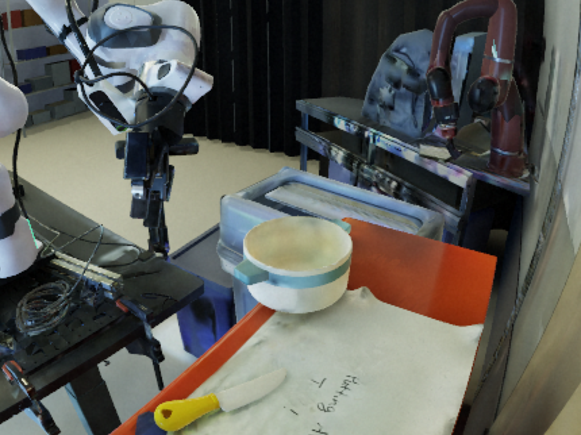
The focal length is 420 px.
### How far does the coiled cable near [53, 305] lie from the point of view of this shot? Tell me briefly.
Around 706 mm.

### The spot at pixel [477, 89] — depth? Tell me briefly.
The depth is 1227 mm.

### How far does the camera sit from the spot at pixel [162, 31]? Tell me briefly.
The camera is 539 mm from the spot at pixel [162, 31].

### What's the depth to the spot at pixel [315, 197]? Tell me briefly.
It's about 1111 mm away.

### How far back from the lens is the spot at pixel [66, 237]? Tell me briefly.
Roughly 1014 mm from the viewpoint.

